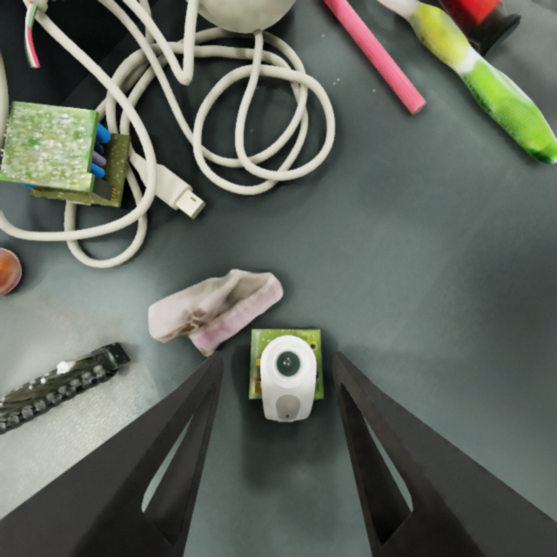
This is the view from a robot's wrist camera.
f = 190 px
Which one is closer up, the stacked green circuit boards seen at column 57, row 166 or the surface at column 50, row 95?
the stacked green circuit boards seen at column 57, row 166

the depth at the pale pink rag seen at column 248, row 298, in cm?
approximately 11.0 cm

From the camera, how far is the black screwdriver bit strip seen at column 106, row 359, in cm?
approximately 10.8 cm

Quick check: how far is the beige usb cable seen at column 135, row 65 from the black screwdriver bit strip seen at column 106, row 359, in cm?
approximately 18.0 cm

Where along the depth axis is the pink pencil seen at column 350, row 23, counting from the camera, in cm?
approximately 12.5 cm

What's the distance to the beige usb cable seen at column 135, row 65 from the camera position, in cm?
approximately 12.3 cm

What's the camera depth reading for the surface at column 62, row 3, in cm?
approximately 10.8 cm

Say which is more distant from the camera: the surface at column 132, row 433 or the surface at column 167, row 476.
the surface at column 167, row 476

